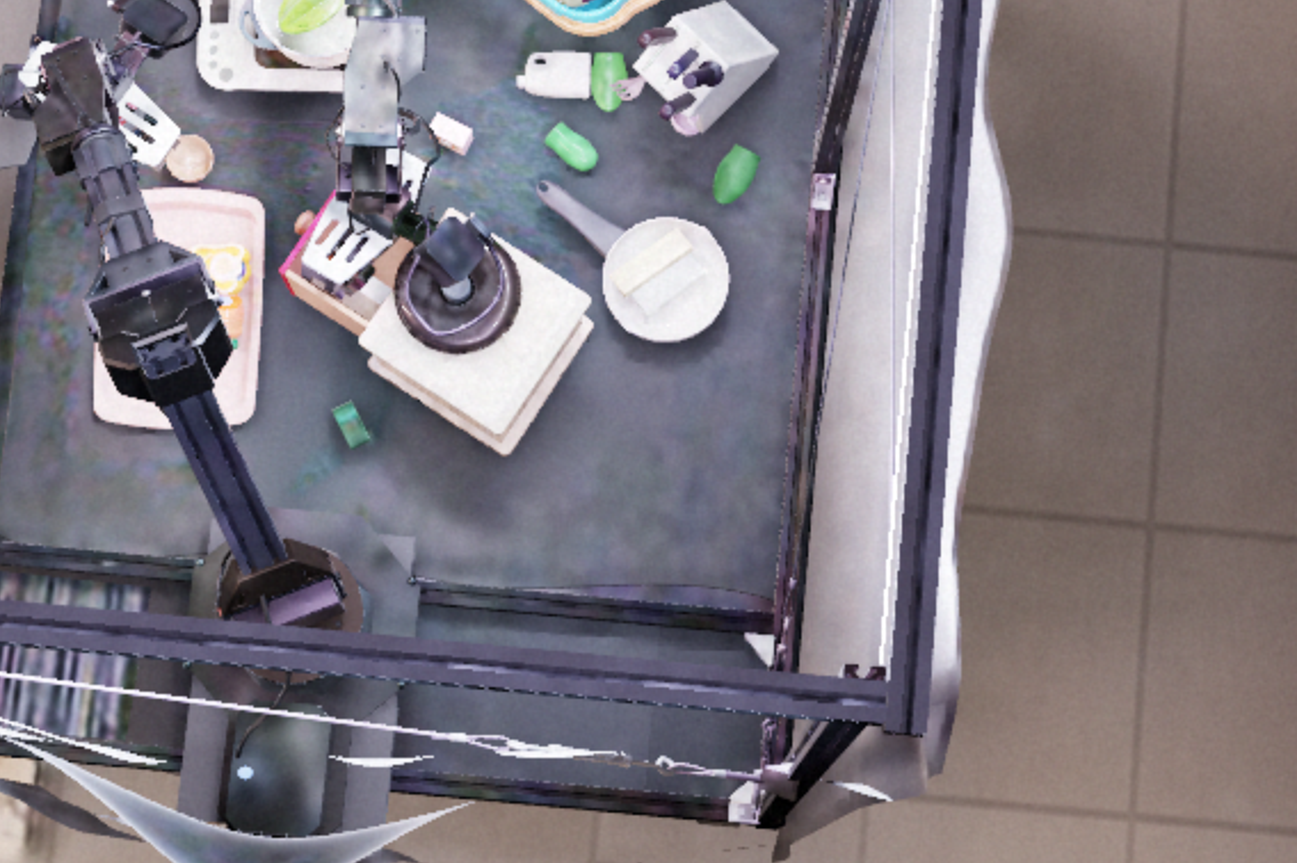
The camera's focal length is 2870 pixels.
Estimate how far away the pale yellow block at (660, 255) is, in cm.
266.3
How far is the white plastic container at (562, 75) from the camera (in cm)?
264.6
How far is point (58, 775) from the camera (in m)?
3.333
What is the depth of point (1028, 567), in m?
3.406
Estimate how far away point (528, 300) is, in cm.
255.8
